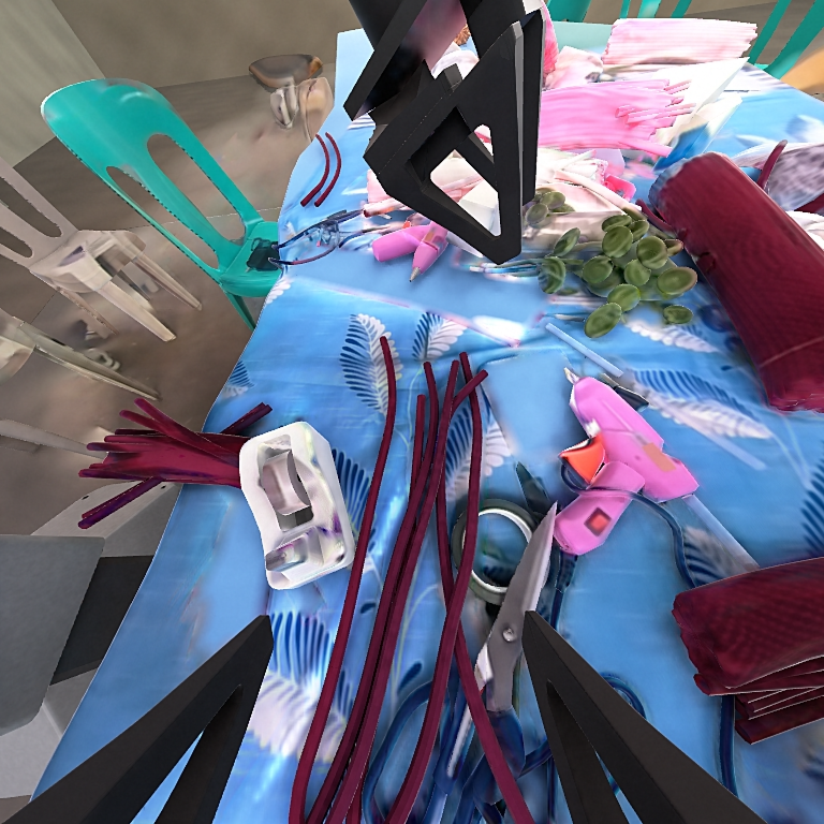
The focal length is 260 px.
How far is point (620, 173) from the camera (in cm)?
37.1
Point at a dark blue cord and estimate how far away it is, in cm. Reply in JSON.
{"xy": [680, 561], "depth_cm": 16.0}
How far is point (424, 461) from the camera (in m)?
0.196
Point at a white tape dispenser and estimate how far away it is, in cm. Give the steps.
Position in the image: (304, 467)
Edge pixels: (275, 430), (317, 579)
Span in the image = √((317 − 275)² + (579 − 430)²) = 155 px
True span ≈ 10.1 cm
Depth = focal length × true span ÷ span in the image = 260 × 10.1 ÷ 155 = 16.9 cm
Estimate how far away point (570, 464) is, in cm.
18.5
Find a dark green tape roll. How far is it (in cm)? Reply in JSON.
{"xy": [497, 508], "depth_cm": 17.6}
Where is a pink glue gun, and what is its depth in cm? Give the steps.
Position in the image: (616, 420)
Edge pixels: (578, 481), (641, 417)
Span in the image = √((641 − 578)² + (481 − 417)²) = 90 px
True span ≈ 6.6 cm
Depth = focal length × true span ÷ span in the image = 260 × 6.6 ÷ 90 = 19.1 cm
